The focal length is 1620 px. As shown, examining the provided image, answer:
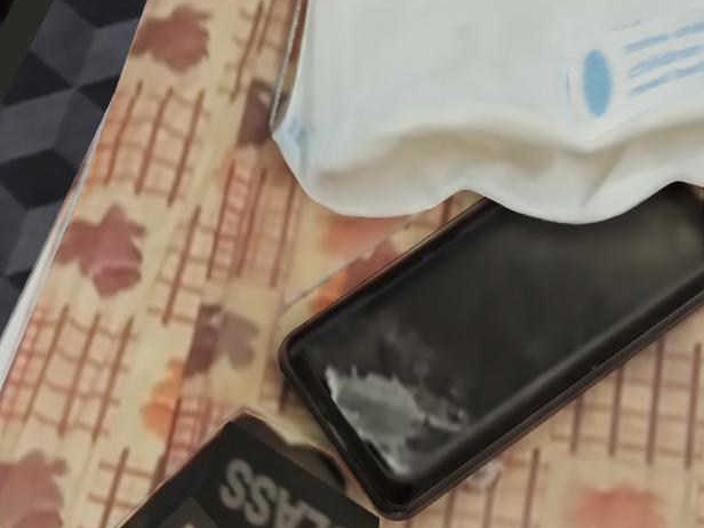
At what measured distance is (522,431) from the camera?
595mm

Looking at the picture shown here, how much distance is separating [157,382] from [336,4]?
17.2cm

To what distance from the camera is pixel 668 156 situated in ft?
2.067

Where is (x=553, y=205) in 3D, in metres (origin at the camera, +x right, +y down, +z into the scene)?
(0.077, -0.023, 0.618)

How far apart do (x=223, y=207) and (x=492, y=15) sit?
0.439ft

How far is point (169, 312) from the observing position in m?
0.639

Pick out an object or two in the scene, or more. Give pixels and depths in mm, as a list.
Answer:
- black phone case (433, 420): 607 mm

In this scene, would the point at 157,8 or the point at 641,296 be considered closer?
the point at 641,296

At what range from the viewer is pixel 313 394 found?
2.007 ft

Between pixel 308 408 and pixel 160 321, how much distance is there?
7.3cm

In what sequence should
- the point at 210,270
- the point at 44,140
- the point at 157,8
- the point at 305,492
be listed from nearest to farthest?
the point at 305,492 → the point at 210,270 → the point at 157,8 → the point at 44,140

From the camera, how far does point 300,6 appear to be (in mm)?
699

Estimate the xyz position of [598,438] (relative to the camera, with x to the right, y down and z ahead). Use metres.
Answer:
(0.091, 0.065, 0.599)

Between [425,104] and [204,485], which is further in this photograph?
[425,104]

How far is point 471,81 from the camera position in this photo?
0.647 metres

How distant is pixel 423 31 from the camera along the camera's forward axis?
2.162 ft

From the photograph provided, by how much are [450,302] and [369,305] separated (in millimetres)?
31

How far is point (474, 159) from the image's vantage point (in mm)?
638
